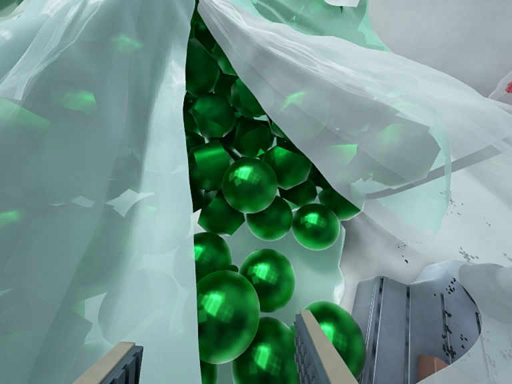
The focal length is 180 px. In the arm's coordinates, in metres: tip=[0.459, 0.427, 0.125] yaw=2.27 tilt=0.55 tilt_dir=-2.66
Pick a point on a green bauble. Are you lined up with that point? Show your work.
Green bauble: pixel (253, 189)
Spot straight below the gripper: (231, 329)
Offset right in the picture: about 0.006 m
Offset up in the picture: about 0.067 m
Picture right, in the arm's axes = (cos(yaw), sin(yaw)) = (cos(2.27), sin(2.27)) = (-0.644, 0.765)
Picture up, in the arm's axes = (-sin(yaw), cos(yaw)) = (-0.765, -0.644)
Move = offset right * picture right + offset up * picture up = 0.006 * (-0.644, 0.765) + 0.067 * (-0.765, -0.644) = (-0.055, -0.039) m
Target = tip + move = (0.459, 0.427) + (-0.055, -0.039) = (0.404, 0.388) m
Distance to move = sqrt((-0.055)^2 + (-0.039)^2) = 0.067 m
Lined up (within 0.02 m)? 0.067 >= 0.02, so no
